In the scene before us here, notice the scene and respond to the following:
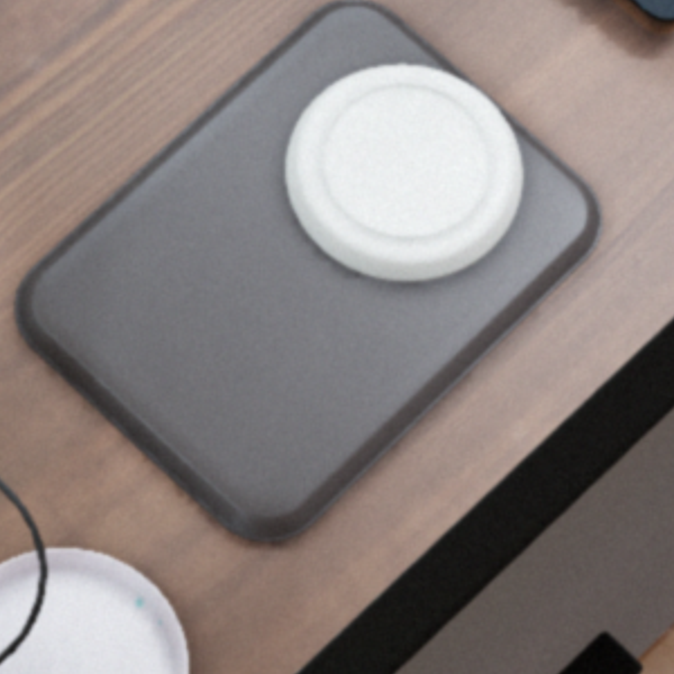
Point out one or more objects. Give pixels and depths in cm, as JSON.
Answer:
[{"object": "white plate", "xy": [398, 205], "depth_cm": 306.2}, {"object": "large dark grey tray", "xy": [266, 317], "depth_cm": 304.4}]

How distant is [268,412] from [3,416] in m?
0.202

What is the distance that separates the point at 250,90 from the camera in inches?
122.67

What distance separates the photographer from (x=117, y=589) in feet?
9.738

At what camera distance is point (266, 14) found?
316.3cm

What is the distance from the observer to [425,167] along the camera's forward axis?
121.11 inches

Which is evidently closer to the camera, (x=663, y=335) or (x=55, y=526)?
(x=663, y=335)

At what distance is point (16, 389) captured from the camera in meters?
3.031

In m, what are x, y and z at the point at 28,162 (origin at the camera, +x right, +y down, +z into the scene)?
(-0.242, -0.136, 3.103)

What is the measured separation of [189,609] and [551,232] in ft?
1.356

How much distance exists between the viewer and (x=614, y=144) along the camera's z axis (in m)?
3.138

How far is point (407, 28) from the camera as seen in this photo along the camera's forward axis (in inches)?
124.49

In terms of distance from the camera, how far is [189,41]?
315.0 cm

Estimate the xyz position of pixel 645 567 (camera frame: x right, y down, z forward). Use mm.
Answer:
(159, 119, 2047)

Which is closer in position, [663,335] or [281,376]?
[663,335]

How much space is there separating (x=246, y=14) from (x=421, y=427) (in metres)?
0.376

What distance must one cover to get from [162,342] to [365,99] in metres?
0.253

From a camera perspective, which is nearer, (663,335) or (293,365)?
(663,335)
